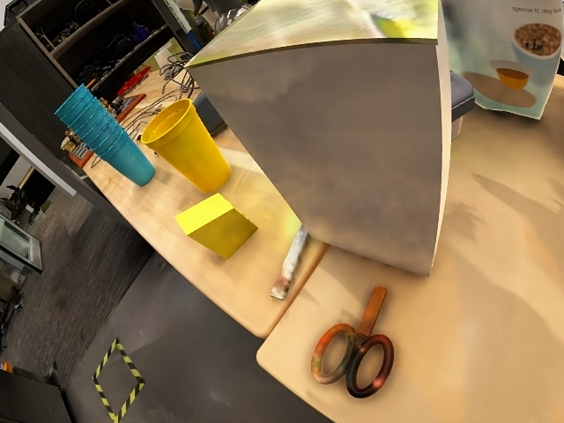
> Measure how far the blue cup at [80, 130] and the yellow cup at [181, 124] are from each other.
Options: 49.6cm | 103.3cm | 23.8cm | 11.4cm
23.8cm
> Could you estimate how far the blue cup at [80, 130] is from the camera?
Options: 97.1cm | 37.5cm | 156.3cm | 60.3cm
37.5cm
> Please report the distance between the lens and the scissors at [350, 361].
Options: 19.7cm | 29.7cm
19.7cm
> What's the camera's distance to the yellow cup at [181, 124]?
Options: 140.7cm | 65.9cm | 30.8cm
30.8cm
